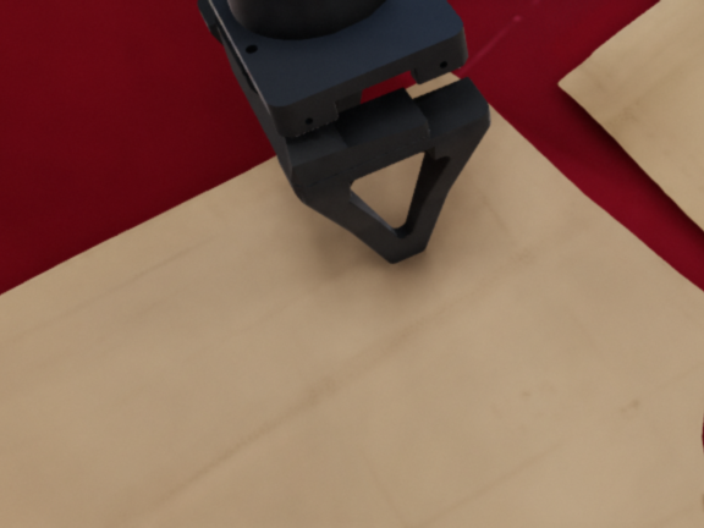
pixel (x=510, y=146) depth value (millimeters): 478
distance from camera to pixel (x=567, y=147) (millimeters): 528
lens-to-pixel (x=329, y=259) distance (millimeters): 463
